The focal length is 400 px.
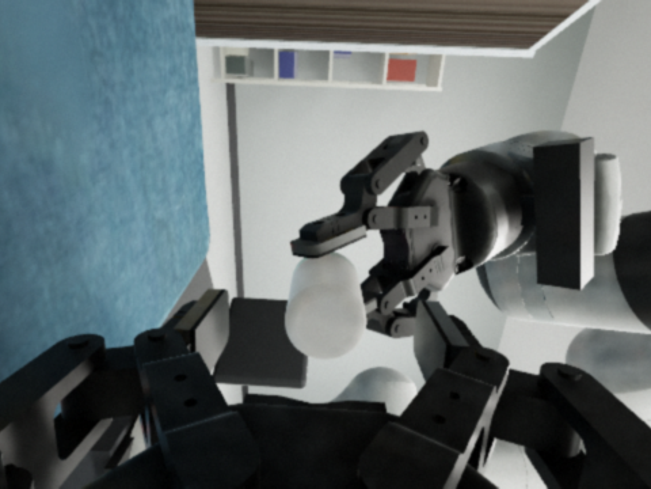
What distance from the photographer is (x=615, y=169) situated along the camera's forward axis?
25.0 cm

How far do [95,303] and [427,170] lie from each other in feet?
1.199

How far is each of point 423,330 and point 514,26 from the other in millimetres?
1601

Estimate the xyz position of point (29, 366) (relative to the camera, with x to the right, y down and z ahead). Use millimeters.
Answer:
(-69, 28, 90)

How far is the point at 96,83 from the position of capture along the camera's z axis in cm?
40.1

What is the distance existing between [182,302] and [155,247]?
0.914 m

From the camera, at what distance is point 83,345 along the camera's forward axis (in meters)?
0.099

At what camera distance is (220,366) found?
1.591m

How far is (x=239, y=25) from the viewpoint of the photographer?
1.456 meters

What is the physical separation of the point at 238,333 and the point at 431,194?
5.158 feet

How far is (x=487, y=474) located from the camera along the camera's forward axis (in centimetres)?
54.6

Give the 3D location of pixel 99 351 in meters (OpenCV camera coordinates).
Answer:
(-0.058, 0.027, 0.100)

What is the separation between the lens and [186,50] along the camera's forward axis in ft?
2.113

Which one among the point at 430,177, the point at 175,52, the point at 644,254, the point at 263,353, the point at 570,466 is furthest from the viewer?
the point at 263,353

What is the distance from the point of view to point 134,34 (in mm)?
474

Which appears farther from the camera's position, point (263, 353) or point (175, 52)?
point (263, 353)

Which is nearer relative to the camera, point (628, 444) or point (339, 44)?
point (628, 444)
